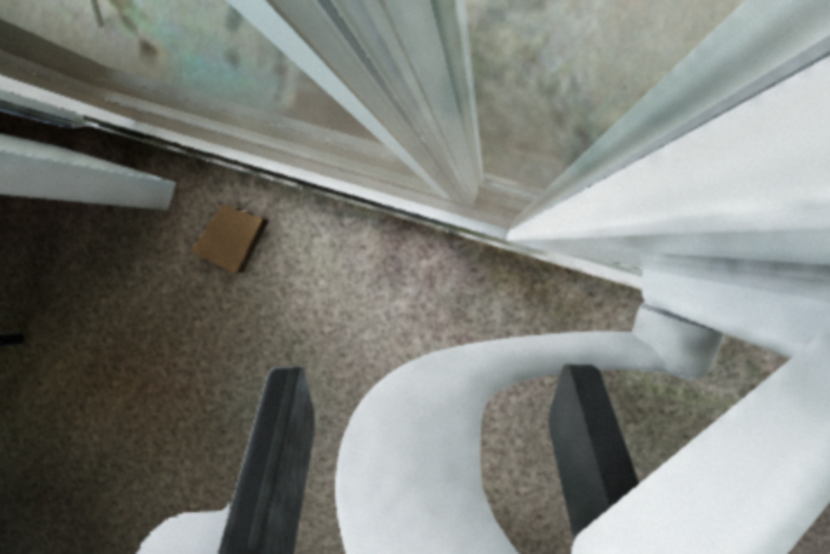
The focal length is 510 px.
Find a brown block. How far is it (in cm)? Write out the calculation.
Location: (238, 245)
Edge pixels: (216, 263), (242, 210)
Size in the image = √((242 - 216)² + (263 - 210)²) = 59 px
True size ≈ 13.4 cm
Depth = focal length × true size / size in the image = 510 × 13.4 / 59 = 115.8 cm
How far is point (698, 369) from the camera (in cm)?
13.8
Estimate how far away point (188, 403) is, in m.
1.193
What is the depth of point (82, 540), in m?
1.259
